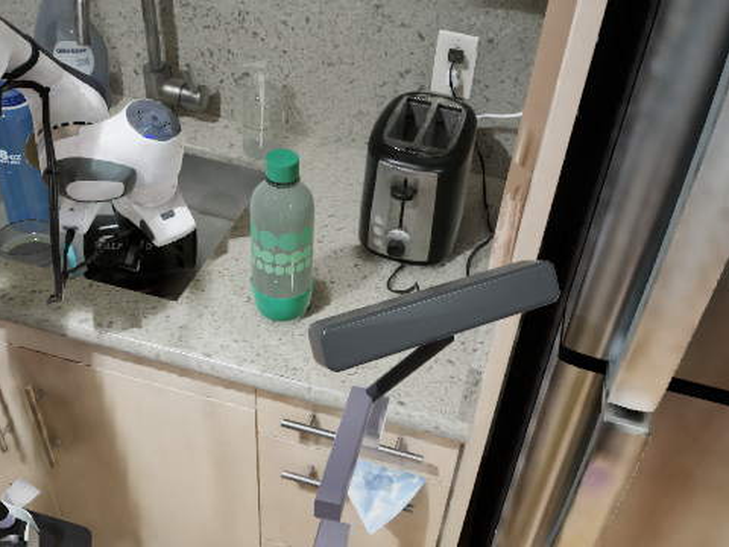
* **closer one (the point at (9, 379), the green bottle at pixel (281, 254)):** green bottle at pixel (281, 254)
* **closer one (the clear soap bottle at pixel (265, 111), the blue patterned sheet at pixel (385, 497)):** blue patterned sheet
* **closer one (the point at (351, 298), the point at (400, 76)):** point at (351, 298)
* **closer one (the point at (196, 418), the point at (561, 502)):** point at (561, 502)
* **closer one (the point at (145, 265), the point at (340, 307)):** point at (340, 307)
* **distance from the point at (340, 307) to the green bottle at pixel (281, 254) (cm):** 16.2
